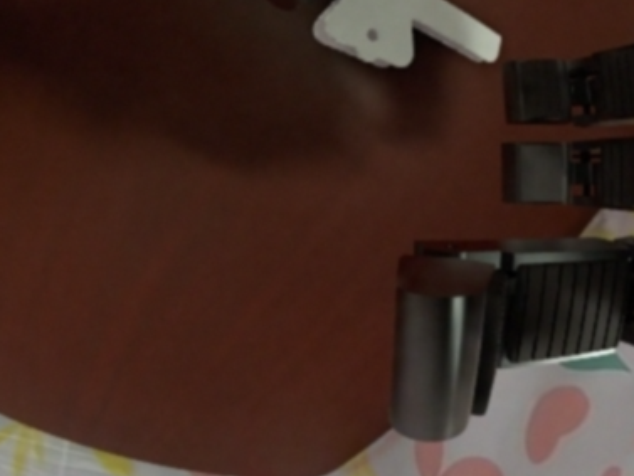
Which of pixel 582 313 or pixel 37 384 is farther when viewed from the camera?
pixel 37 384

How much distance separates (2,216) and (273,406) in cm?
24.9

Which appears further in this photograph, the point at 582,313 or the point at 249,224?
the point at 249,224

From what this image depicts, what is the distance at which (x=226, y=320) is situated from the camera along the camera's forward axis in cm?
23.5

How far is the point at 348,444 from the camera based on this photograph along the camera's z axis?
1.257ft

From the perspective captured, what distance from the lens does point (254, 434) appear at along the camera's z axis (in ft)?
1.059

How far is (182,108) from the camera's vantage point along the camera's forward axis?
16.0cm

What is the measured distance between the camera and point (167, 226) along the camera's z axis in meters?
0.190

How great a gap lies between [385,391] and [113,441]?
0.267m

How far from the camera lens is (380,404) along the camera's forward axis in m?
0.346

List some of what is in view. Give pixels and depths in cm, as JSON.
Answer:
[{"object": "white bag clip", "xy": [389, 19], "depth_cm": 14.5}]

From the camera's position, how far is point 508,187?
124 millimetres

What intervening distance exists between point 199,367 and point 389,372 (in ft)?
0.533

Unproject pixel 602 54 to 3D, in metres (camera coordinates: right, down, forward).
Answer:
(0.095, -0.060, 0.088)

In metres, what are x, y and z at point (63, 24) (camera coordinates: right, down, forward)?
(-0.117, -0.090, 0.122)

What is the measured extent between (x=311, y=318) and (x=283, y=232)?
2.89 inches

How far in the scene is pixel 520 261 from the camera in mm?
64
